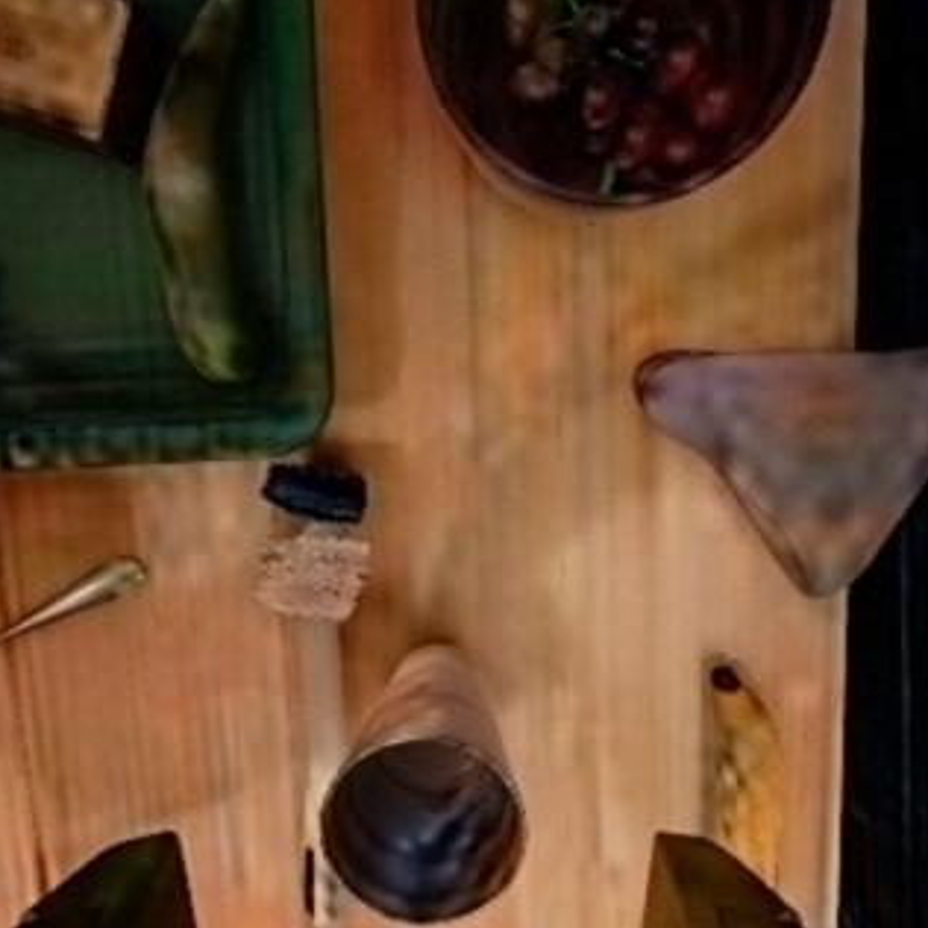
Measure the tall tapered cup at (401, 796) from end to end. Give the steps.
True size ≈ 7.2 cm
Opposite edges: (320, 822), (510, 762)
Apparent size = √((510 - 320)² + (822 - 762)²) = 199 px
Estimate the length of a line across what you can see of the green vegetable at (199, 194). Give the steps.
True size ≈ 15.2 cm
Opposite edges: (192, 26), (207, 375)
Apparent size = √((207 - 192)² + (375 - 26)²) = 349 px
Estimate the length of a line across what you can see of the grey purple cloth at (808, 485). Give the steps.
True size ≈ 12.6 cm
Opposite edges: (805, 350), (811, 598)
Apparent size = √((811 - 805)² + (598 - 350)²) = 248 px
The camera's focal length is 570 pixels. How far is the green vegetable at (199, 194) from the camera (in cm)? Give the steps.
Distance from the camera = focal length · true size / apparent size = 570 · 15.2 / 349 = 24.8 cm
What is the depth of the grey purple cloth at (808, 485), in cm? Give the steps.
Distance from the camera = focal length · true size / apparent size = 570 · 12.6 / 248 = 29.0 cm
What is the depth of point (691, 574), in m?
0.297
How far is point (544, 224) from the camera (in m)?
0.280
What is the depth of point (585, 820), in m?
0.313
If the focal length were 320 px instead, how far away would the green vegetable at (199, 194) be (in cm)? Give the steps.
Distance from the camera = focal length · true size / apparent size = 320 · 15.2 / 349 = 13.9 cm
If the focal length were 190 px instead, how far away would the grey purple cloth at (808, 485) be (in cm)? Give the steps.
Distance from the camera = focal length · true size / apparent size = 190 · 12.6 / 248 = 9.7 cm
